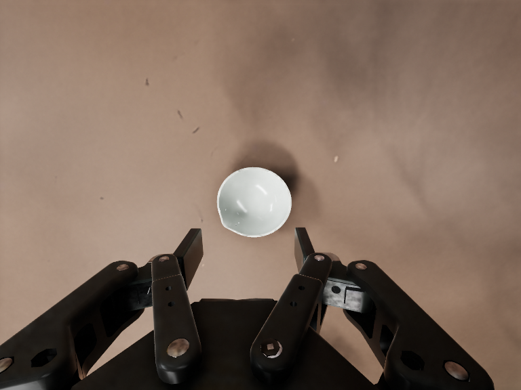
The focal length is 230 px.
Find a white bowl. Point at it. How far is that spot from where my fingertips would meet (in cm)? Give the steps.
Where the fingertips would meet: at (249, 237), depth ~ 16.6 cm
White bowl: at (252, 208), depth ~ 23.2 cm
Forward = object depth - fingertip depth = 23.2 - 16.6 = 6.6 cm
Right of the fingertips ~ 0.0 cm
Down from the fingertips ~ -1.7 cm
Straight-line distance = sqrt(forward**2 + right**2 + down**2) = sqrt(6.6**2 + 0.0**2 + (-1.7)**2) = 6.8 cm
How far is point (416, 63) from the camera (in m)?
0.197
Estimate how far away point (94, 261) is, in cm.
25.8
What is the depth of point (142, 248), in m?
0.253
